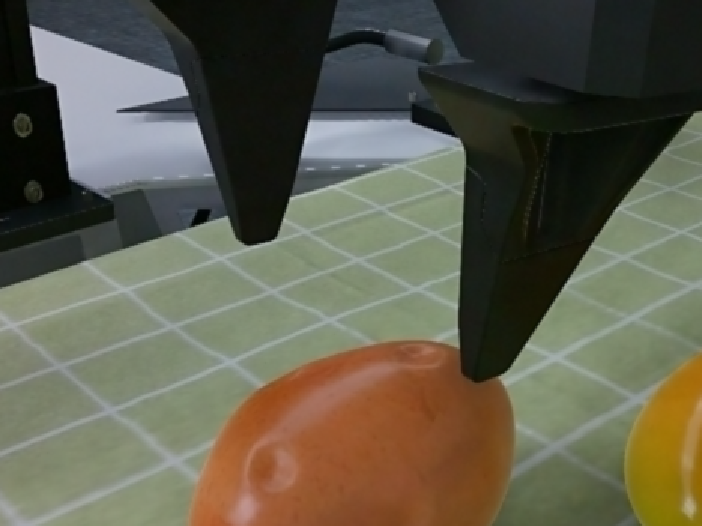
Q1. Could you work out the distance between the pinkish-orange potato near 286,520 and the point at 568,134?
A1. 109 mm

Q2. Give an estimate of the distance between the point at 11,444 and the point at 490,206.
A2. 217 mm

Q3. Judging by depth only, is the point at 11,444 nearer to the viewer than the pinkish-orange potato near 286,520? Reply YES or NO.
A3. NO

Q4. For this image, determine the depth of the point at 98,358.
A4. 391 mm

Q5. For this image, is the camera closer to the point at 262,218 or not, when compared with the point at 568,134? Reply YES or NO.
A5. NO

